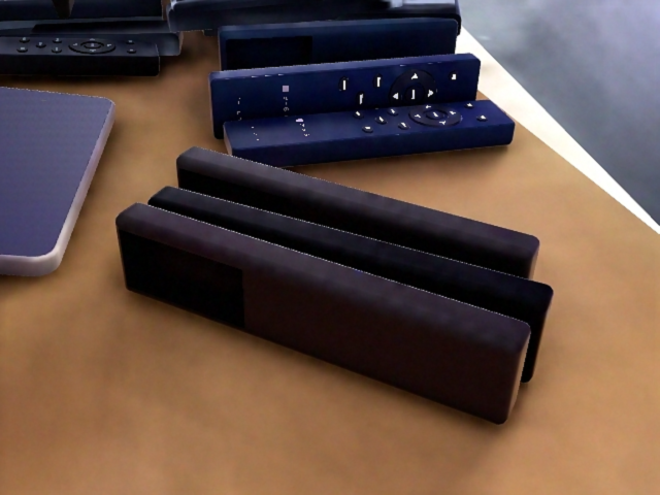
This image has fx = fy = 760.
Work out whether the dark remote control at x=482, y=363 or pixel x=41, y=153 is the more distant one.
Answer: pixel x=41, y=153
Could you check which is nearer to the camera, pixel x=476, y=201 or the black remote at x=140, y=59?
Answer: pixel x=476, y=201
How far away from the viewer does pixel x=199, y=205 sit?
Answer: about 28.3 centimeters
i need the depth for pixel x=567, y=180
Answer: about 37.9 centimeters
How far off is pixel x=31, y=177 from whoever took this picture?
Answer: about 34.0 centimeters
